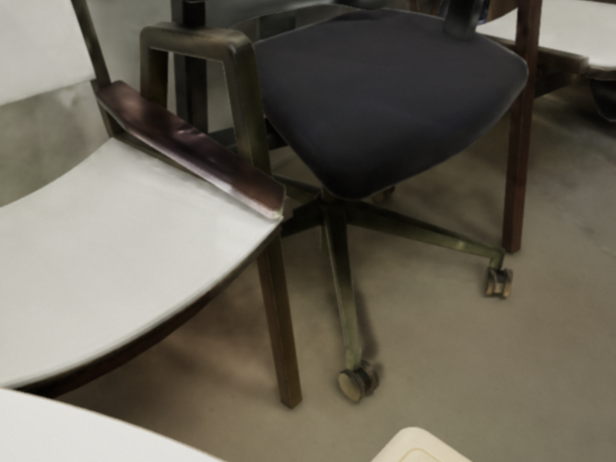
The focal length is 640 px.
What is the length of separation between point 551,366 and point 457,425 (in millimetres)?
240

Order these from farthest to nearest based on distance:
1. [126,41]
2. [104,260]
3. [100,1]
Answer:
[126,41] > [100,1] > [104,260]

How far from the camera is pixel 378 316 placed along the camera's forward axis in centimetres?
130.1

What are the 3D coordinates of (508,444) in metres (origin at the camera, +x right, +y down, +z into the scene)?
(0.333, 0.356, 1.069)

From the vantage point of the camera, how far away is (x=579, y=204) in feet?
5.333

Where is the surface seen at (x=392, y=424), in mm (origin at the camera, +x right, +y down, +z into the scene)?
(144, 331, 1097)

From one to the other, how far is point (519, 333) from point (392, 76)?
56.2cm

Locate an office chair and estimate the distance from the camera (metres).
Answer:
[444, 80], 1.108 metres

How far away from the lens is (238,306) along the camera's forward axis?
131.9 centimetres

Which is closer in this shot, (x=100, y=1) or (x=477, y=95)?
(x=477, y=95)

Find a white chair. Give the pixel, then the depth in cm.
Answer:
(167, 210), 89.4 cm

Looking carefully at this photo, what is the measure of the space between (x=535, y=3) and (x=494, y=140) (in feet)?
2.336

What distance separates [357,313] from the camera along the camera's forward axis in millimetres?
1307

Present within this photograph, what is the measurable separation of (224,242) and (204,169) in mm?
113

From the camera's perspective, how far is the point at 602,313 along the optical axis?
131.7 centimetres

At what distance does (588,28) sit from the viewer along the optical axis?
150.2cm

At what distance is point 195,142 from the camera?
2.994 feet

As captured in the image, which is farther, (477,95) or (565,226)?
(565,226)

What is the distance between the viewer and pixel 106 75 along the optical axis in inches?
41.26
